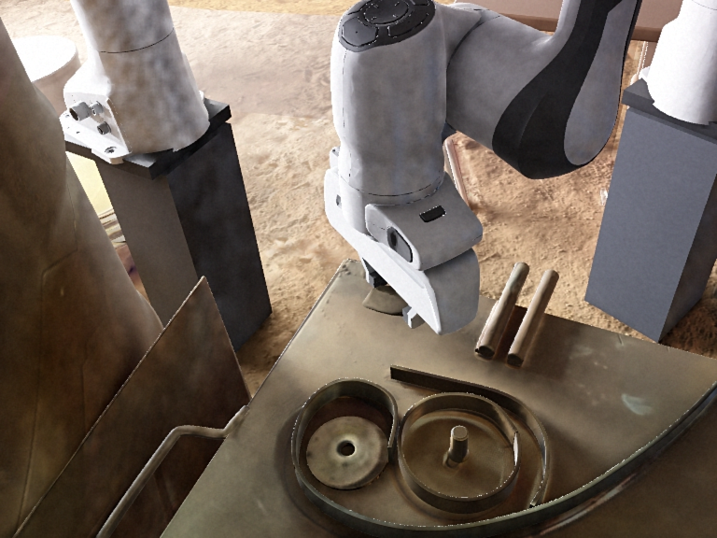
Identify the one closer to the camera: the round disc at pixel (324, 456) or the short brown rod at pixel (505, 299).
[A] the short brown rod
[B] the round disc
[B]
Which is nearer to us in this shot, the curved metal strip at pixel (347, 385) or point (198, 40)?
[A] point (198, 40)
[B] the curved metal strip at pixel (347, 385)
[B]
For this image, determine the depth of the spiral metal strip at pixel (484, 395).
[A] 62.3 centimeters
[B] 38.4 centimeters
[A]
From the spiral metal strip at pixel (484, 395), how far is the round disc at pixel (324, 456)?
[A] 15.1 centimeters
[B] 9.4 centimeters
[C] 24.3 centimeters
[A]
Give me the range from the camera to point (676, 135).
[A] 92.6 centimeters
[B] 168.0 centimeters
[A]
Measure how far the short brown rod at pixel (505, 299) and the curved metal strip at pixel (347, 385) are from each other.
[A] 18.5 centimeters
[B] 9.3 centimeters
[A]
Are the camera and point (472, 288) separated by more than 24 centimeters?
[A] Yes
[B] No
[A]
